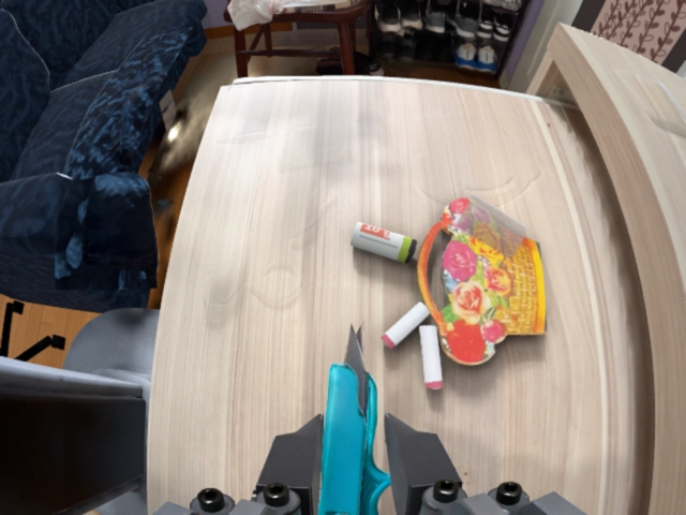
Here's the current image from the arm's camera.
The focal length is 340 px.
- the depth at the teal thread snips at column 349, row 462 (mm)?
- Around 106 mm.
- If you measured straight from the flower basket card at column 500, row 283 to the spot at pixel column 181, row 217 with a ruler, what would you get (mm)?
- Roughly 226 mm in a straight line.
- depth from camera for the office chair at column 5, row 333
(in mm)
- Looks like 778 mm.
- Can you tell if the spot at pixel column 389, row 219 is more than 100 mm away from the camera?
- Yes.
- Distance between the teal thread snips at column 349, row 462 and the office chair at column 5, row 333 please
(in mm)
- My estimate is 1409 mm.
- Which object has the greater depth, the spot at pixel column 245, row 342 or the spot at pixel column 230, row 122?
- Farther: the spot at pixel column 230, row 122
